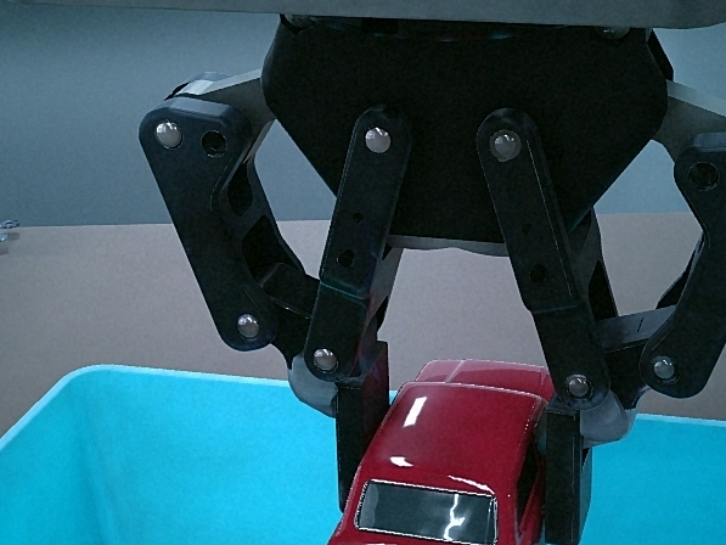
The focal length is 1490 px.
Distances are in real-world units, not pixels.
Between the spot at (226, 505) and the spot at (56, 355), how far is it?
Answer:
around 10.8 inches
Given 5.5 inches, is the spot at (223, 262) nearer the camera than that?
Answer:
nope
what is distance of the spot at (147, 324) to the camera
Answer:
around 32.5 inches
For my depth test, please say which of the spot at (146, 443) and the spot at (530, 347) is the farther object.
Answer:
the spot at (530, 347)
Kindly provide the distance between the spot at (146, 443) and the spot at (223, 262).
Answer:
around 9.2 inches
